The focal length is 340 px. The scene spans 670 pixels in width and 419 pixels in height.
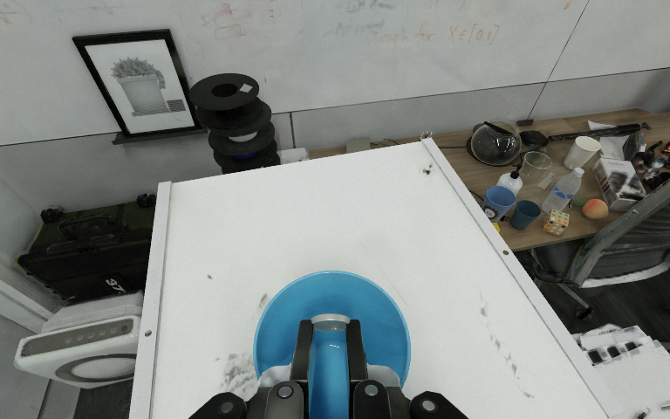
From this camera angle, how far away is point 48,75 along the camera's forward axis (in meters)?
1.018

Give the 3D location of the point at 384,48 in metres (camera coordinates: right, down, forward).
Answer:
(0.171, -0.559, 1.167)

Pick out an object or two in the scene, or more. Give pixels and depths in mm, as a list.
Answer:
- glass pot (491, 153): 1299 mm
- water bottle (574, 179): 1090 mm
- white paper cup (584, 151): 1276 mm
- filament spool (262, 133): 1059 mm
- white air purifier (107, 330): 1183 mm

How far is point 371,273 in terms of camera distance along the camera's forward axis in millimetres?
286

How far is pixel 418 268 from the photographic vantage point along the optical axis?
289 mm

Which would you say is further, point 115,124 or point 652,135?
point 652,135

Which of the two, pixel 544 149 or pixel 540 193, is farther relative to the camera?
pixel 544 149

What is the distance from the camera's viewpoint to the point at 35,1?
2.886 ft

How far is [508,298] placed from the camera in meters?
0.270

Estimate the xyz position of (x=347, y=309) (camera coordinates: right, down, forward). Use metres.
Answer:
(0.008, 0.063, 0.213)

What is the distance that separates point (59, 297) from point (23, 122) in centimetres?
77.3

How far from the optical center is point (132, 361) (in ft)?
4.283

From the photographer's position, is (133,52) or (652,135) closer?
(133,52)

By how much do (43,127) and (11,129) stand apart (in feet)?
0.307

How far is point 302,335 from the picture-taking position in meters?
0.145

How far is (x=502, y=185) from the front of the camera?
45.37 inches

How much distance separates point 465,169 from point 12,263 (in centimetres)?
176.4

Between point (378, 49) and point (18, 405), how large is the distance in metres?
1.931
